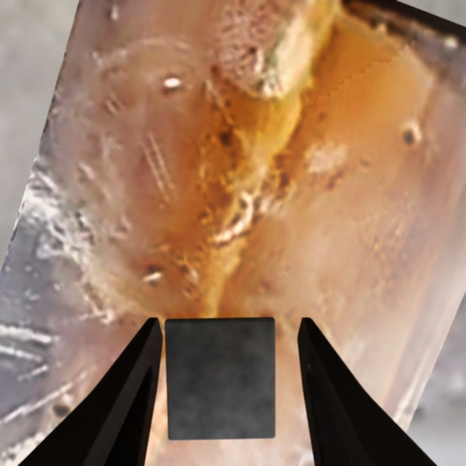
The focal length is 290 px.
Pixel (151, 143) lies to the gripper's left.
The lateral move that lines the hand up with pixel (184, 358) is 2.3 centimetres left.
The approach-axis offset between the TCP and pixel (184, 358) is 0.9 centimetres.
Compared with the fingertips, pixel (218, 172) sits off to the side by 0.6 centimetres left.
